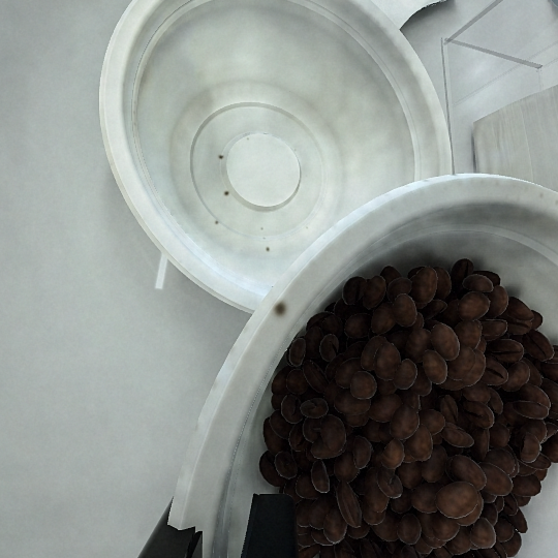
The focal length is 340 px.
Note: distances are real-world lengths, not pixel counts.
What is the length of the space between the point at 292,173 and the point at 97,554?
20.2cm

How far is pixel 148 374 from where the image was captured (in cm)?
16.0

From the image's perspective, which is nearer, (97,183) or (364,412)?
(364,412)

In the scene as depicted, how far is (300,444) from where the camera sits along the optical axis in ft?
0.315

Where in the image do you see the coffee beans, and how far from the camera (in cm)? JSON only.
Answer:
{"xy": [420, 462], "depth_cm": 10.3}

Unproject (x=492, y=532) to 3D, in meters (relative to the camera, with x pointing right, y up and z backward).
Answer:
(0.058, -0.069, -0.093)

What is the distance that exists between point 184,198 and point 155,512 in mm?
147

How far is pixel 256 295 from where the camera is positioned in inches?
4.90

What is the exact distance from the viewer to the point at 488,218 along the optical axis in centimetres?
8.6

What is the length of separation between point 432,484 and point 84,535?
0.146 meters

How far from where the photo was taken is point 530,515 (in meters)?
0.121

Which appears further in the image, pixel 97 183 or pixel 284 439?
pixel 97 183

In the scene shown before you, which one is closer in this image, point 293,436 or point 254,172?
point 293,436

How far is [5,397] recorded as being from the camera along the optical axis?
0.140 m

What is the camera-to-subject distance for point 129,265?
0.523 ft

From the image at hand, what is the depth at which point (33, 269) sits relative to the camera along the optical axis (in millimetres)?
146

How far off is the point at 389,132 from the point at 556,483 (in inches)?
6.56

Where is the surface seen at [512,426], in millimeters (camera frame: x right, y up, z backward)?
(77, -48, -111)
